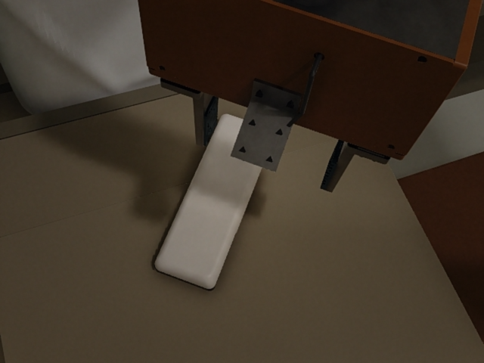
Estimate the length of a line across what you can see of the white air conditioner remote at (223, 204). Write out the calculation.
Real size ~ 5.5 cm
Endpoints: (187, 190), (244, 213)
Apparent size = sqrt((244 - 187)**2 + (213 - 190)**2) = 61 px
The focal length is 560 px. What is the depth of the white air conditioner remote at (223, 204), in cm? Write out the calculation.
Depth = focal length * real size / apparent size = 560 * 5.5 / 61 = 50.5 cm
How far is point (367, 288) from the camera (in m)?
0.49
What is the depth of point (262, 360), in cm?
46.0
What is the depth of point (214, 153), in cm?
52.2
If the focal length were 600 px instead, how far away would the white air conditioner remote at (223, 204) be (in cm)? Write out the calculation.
Depth = focal length * real size / apparent size = 600 * 5.5 / 61 = 54.1 cm
